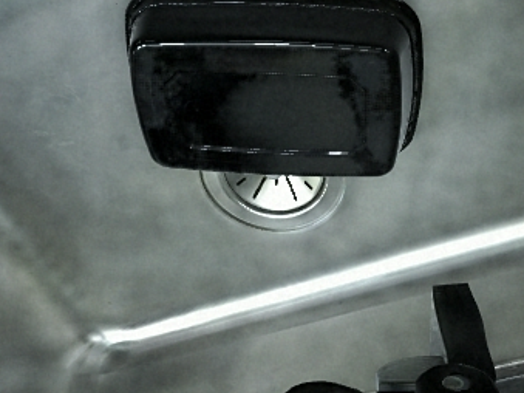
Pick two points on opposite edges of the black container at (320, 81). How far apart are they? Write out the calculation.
True span: about 20.3 cm
Edge pixels: (131, 82), (423, 82)
Apparent span = 423 - 131 = 292 px
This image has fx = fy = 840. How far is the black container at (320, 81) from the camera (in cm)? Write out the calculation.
Depth = focal length * true span / apparent span = 840 * 20.3 / 292 = 58.4 cm
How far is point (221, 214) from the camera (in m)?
0.709
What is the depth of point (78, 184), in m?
0.695
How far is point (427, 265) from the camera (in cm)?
70.6
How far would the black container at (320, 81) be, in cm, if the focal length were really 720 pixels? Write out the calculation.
Depth = focal length * true span / apparent span = 720 * 20.3 / 292 = 50.1 cm
